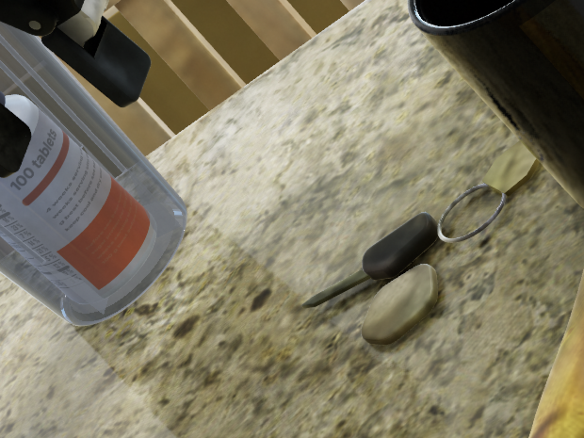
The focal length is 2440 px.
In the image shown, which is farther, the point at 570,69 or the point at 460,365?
the point at 460,365

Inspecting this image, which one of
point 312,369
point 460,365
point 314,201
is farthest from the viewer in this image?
point 314,201

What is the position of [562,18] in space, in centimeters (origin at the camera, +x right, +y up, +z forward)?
(8.6, 6.4, 77.0)

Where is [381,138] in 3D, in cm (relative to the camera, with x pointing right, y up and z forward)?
(3.6, 3.2, 97.7)

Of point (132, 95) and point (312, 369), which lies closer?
point (132, 95)

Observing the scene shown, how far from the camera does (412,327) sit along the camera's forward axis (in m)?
0.870

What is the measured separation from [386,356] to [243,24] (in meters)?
1.164

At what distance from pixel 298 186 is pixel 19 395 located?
0.153 metres

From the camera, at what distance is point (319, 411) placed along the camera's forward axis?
0.876m

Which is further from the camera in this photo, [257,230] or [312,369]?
[257,230]

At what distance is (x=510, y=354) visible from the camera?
0.821m

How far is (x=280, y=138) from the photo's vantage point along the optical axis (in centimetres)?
103.6

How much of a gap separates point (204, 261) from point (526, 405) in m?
0.244

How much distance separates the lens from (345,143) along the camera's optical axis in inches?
39.17

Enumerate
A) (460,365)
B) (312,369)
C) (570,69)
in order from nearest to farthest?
1. (570,69)
2. (460,365)
3. (312,369)

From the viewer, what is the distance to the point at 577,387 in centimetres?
72.1

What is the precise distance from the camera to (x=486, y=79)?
796 mm

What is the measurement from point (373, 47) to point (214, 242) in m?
0.108

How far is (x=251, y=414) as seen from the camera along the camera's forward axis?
90.6cm

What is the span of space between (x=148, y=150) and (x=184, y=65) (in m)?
0.050

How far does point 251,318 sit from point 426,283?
0.101m

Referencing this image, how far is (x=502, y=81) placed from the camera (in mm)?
792

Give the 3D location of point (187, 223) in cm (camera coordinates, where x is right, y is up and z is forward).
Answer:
(-4.4, -0.2, 104.0)
